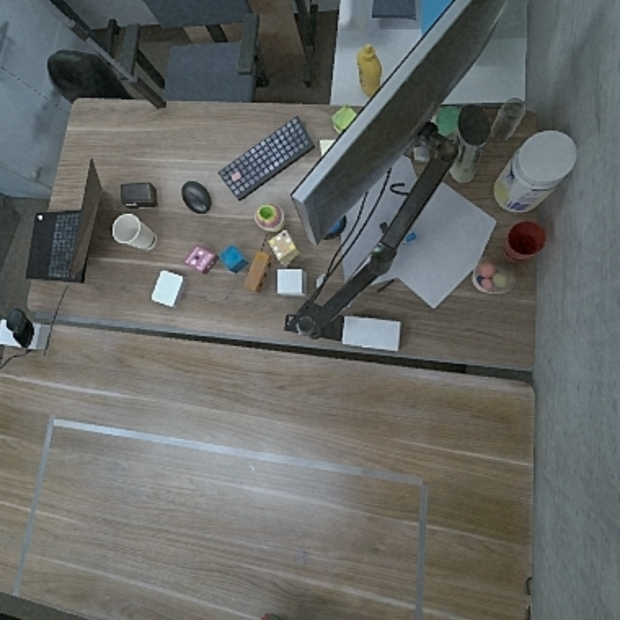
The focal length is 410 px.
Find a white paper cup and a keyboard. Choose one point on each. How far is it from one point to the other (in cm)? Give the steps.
White paper cup: at (132, 229), depth ≈ 121.2 cm
Keyboard: at (265, 154), depth ≈ 119.2 cm
Offset across the image ≈ 45.3 cm
Depth offset = 121.2 − 119.2 = 2.0 cm
Distance = √(offset across the image² + depth offset²) = √(45.3² + 2.0²) = 45.3 cm
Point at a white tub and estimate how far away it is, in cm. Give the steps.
Position in the image: (521, 193)
Edges: (500, 205), (568, 137)
Size in the image = √((568 − 500)² + (205 − 137)²) = 96 px
True size ≈ 21.9 cm
Depth = focal length × true size ÷ size in the image = 410 × 21.9 ÷ 96 = 93.5 cm
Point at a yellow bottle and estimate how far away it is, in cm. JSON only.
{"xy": [364, 61], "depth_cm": 116.5}
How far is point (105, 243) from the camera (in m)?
1.27
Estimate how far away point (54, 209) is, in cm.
133.8
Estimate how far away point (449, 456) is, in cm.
93.9
